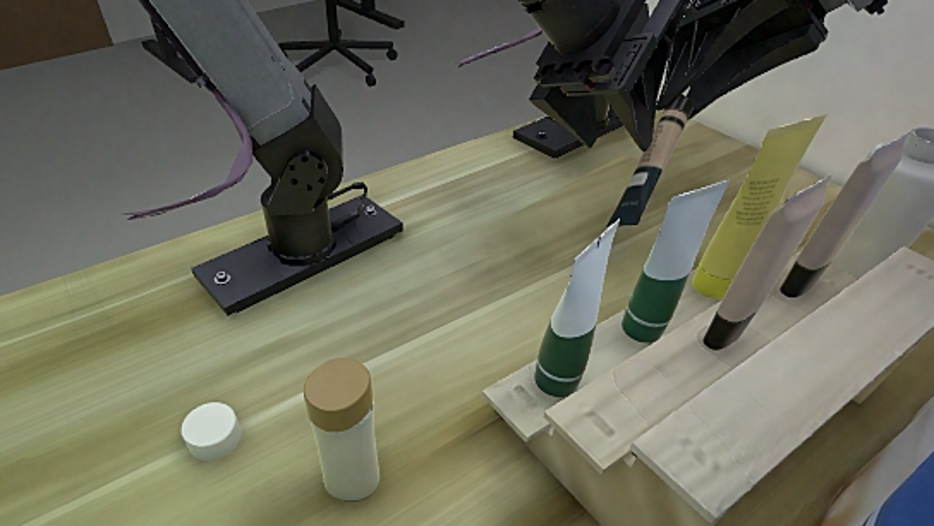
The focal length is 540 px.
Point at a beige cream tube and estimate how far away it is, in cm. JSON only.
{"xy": [790, 226], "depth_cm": 29.7}
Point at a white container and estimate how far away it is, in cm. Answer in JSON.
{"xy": [351, 461], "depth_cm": 34.0}
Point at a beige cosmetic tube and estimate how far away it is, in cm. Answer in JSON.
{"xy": [845, 220], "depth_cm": 35.8}
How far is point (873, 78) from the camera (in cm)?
61.2
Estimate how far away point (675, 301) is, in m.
0.40
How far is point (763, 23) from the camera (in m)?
0.47
